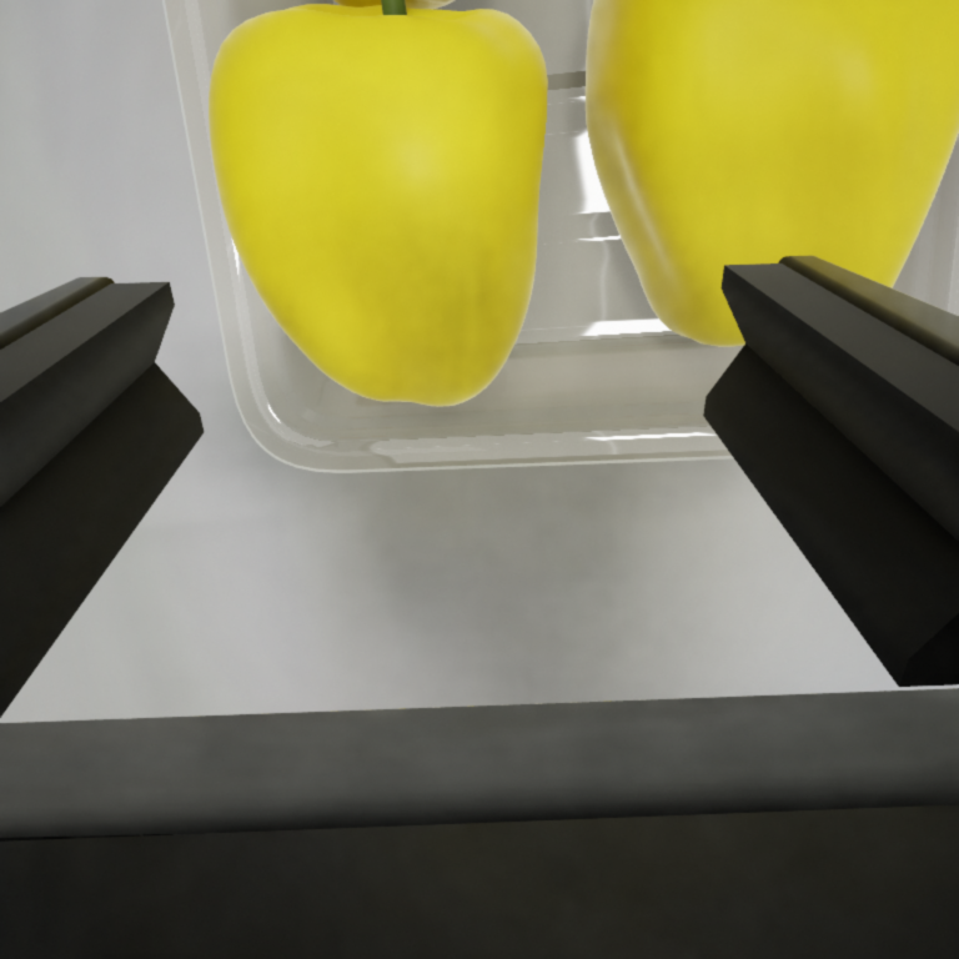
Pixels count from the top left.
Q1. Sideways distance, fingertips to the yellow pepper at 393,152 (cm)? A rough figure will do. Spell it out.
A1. one centimetre left

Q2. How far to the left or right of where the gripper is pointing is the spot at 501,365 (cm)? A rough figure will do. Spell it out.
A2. one centimetre right

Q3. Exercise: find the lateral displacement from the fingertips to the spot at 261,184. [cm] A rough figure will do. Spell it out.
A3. four centimetres left

